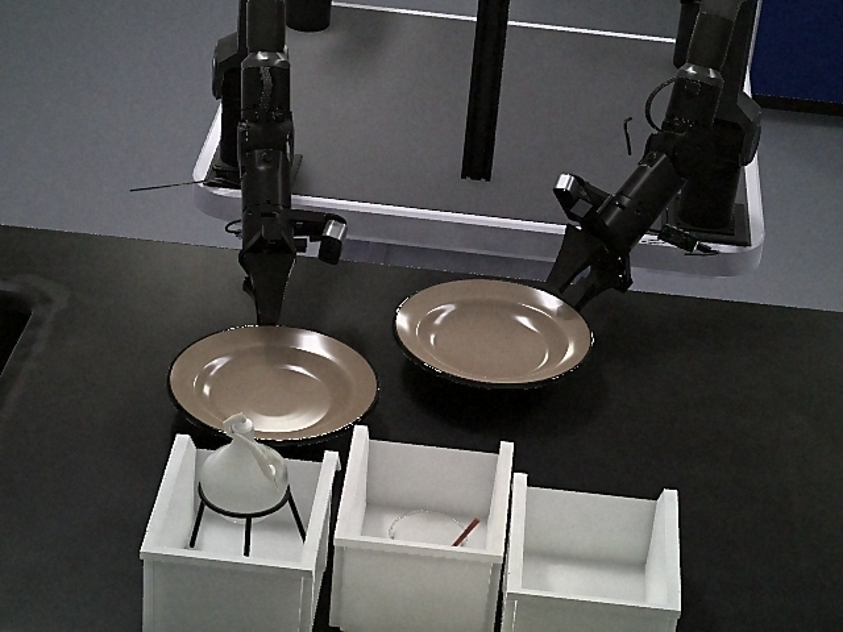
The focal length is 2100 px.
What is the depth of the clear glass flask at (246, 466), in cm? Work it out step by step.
Real size ≈ 7.5 cm
Edges: (210, 502), (267, 446)
Size in the image = √((267 − 210)² + (502 − 446)²) = 80 px
Depth = focal length × real size ÷ size in the image = 2100 × 7.5 ÷ 80 = 196.9 cm
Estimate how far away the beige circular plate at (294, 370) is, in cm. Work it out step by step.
Real size ≈ 23.0 cm
Edges: (171, 363), (375, 408)
Size in the image = √((375 − 171)² + (408 − 363)²) = 209 px
Depth = focal length × real size ÷ size in the image = 2100 × 23.0 ÷ 209 = 231.1 cm
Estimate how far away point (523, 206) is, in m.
2.766
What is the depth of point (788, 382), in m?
2.436
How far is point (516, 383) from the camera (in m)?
2.287
